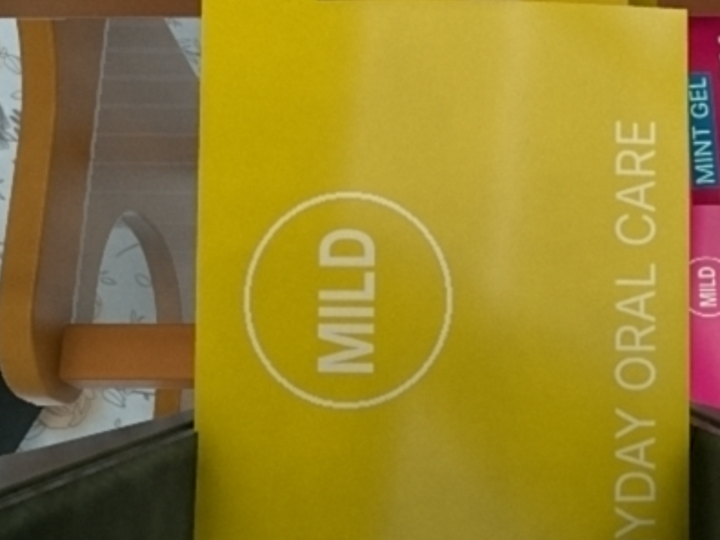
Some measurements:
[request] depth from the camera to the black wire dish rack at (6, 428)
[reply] Around 416 millimeters
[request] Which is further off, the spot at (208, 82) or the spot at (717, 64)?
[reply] The spot at (717, 64)
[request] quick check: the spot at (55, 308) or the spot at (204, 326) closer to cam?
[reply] The spot at (204, 326)
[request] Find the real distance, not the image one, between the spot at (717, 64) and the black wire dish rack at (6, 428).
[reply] Around 300 millimeters
